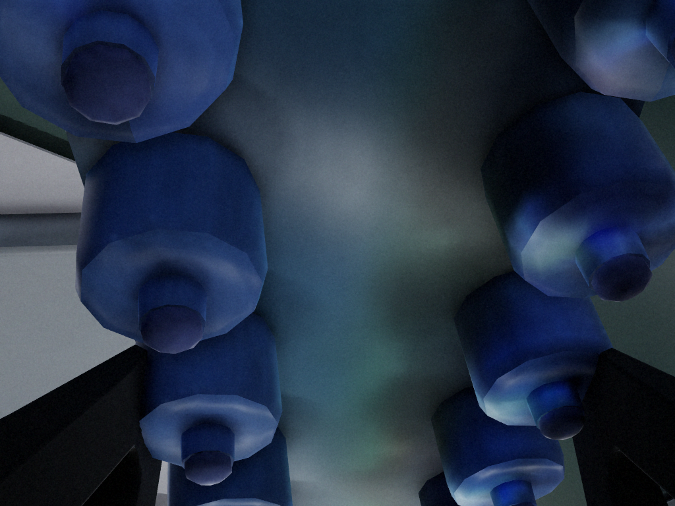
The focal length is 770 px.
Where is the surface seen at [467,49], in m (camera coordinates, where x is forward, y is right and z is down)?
(0.077, 0.013, -0.020)

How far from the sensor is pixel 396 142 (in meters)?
0.085

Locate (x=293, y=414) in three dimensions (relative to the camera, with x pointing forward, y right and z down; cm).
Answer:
(12.3, -0.7, 2.6)

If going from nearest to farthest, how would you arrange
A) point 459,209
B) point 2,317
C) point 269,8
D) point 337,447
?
point 269,8 → point 459,209 → point 337,447 → point 2,317

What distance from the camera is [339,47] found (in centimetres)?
7.5

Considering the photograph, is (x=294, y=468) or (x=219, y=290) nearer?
(x=219, y=290)

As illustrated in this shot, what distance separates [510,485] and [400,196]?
0.054 m

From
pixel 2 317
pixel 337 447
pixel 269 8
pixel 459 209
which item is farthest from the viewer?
pixel 2 317

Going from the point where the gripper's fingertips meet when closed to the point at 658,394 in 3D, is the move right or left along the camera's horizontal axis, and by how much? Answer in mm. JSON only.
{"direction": "right", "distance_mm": 29}

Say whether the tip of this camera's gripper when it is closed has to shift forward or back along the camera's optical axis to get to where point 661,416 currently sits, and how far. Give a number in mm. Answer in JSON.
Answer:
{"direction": "back", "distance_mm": 28}

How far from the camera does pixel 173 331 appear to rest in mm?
72

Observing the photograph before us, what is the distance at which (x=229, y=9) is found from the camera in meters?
0.057

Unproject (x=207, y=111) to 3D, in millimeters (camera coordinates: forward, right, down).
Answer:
(78, -13, -14)

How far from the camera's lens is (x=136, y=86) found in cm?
5.2

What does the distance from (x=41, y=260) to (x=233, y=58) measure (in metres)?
0.199

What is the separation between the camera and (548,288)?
0.085 m

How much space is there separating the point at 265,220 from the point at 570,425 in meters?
0.046

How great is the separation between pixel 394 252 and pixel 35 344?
0.207 m

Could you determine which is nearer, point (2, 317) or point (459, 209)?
point (459, 209)

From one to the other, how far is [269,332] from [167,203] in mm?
37

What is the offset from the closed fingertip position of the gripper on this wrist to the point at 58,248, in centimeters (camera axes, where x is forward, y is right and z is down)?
(13.0, -9.0, -1.9)

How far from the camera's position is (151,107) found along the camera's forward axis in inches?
2.37

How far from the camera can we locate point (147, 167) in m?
0.076

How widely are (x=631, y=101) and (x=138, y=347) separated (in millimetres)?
67

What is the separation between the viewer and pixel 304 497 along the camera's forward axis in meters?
0.146

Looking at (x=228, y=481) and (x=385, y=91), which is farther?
(x=228, y=481)

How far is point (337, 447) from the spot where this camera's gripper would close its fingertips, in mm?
31
